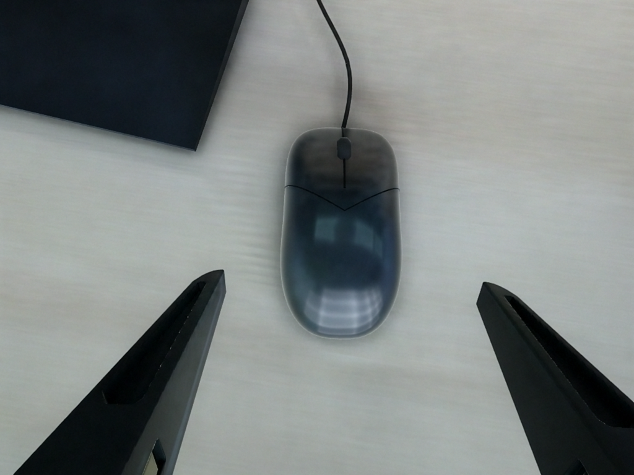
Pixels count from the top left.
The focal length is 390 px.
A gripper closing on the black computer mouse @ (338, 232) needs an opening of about 4.9 centimetres.
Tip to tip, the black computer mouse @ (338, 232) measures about 9.6 centimetres.
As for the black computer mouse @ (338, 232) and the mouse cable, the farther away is the mouse cable.
